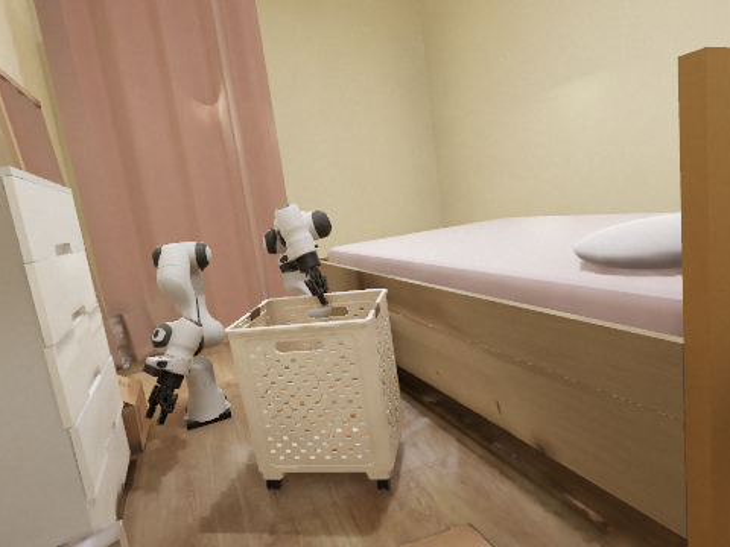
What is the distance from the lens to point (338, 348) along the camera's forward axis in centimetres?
115.4

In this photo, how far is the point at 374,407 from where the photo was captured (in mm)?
1174

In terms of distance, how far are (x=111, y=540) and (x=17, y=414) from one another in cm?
34.8

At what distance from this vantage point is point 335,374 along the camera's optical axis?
3.855 ft

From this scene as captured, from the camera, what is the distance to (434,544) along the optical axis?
97.2 centimetres

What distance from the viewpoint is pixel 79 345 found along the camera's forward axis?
1196 mm

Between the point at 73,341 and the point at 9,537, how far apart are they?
433mm

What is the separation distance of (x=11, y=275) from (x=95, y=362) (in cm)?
46.2

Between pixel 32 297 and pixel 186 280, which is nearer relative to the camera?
pixel 32 297

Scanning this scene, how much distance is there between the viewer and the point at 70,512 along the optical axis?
3.358 ft

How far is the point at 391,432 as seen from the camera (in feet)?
4.077

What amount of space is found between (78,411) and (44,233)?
428 mm

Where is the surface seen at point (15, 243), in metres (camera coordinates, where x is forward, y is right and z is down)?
(0.939, -0.722, -0.061)

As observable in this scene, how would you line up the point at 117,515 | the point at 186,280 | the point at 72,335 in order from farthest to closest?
the point at 186,280 > the point at 117,515 > the point at 72,335

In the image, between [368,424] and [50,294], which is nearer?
[50,294]

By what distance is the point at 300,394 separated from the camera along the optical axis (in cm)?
121.0

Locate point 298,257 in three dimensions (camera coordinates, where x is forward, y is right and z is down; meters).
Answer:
(1.410, -0.209, -0.050)
